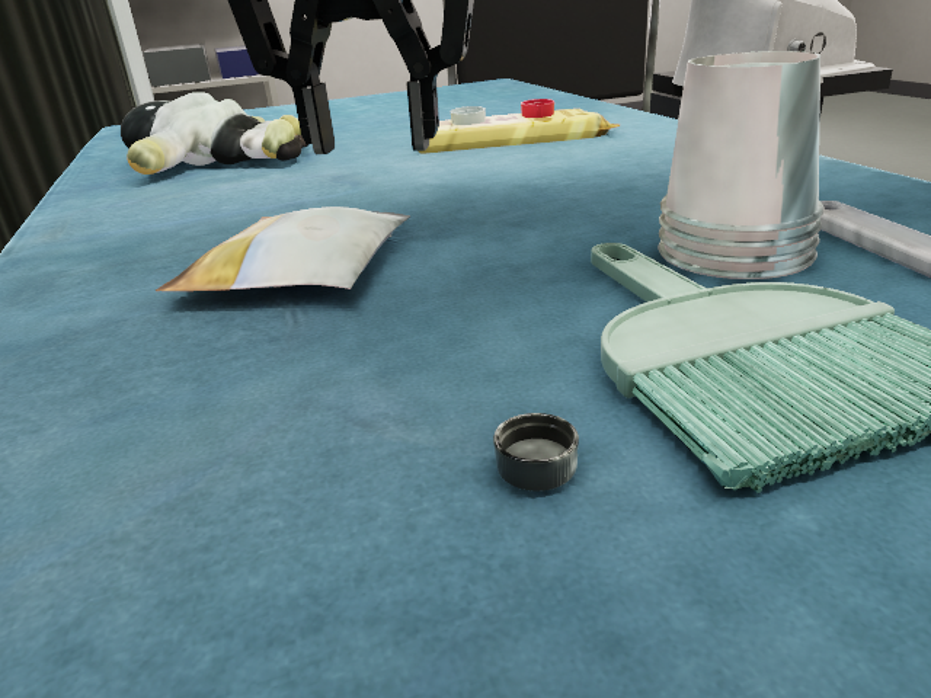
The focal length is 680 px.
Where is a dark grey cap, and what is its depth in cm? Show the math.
Position in the image: (525, 454)
Edges: (494, 452), (577, 452)
Span in the image = 577 - 494 = 83 px
Physical span: about 2.5 cm
Distance = focal length * physical span / span in the image = 680 * 2.5 / 83 = 20.5 cm
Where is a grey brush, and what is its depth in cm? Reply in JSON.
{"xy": [911, 249], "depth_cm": 32.5}
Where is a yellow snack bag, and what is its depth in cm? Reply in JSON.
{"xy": [498, 131], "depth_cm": 63.1}
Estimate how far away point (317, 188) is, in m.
0.549
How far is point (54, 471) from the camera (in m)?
0.233
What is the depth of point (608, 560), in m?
0.180
